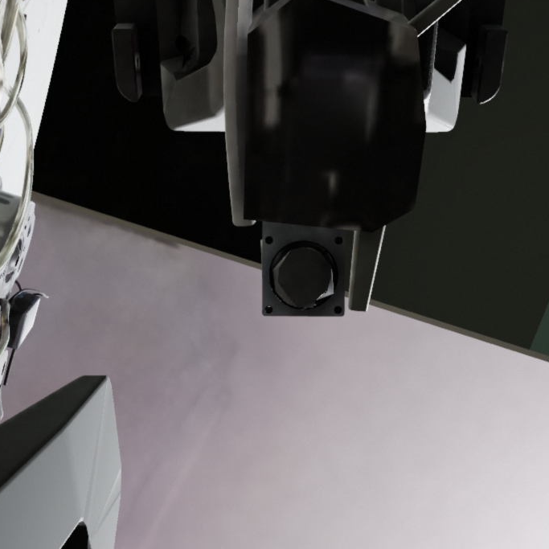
Of pixel [318, 211] and pixel [469, 13], the one with the larger depth is pixel [469, 13].
Between pixel [135, 424] and pixel [370, 146], the nearer to the camera turns out to be pixel [370, 146].
The camera sees pixel [240, 115] at a depth of 12.3 cm.
The scene depth at pixel [124, 330] is 132.6 cm.
